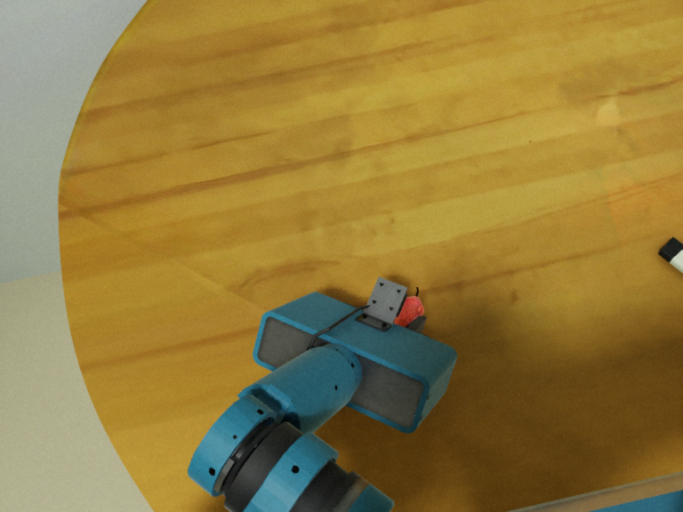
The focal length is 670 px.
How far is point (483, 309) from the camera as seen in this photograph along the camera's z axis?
69.6cm

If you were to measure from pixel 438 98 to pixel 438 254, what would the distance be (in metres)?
0.22

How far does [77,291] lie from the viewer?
74.3 cm

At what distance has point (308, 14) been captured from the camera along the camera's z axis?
0.93m

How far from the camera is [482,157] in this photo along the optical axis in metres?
0.79

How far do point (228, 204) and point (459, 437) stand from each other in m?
0.37

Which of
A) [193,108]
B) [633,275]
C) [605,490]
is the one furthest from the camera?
[193,108]

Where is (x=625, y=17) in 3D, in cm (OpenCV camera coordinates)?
(37.1, -31.2, 87.9)

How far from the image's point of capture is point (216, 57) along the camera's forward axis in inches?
35.45

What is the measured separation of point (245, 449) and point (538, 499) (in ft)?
1.16

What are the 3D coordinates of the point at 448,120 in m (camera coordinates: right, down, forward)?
(0.130, -0.165, 0.819)

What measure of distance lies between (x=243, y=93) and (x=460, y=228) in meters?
0.34

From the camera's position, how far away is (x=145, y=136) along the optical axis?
2.767ft

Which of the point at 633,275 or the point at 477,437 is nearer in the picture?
the point at 477,437

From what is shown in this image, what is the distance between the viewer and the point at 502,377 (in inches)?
26.00

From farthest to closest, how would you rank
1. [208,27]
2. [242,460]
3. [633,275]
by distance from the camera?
[208,27] > [633,275] > [242,460]

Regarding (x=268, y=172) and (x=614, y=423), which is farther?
(x=268, y=172)

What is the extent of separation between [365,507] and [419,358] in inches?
7.26

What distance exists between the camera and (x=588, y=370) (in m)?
0.66

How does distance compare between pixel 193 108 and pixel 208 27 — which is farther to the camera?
pixel 208 27

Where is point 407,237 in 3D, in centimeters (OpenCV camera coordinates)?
(7.3, -2.0, 74.4)

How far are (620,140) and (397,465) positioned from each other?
456 millimetres

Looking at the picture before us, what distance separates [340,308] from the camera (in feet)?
1.88
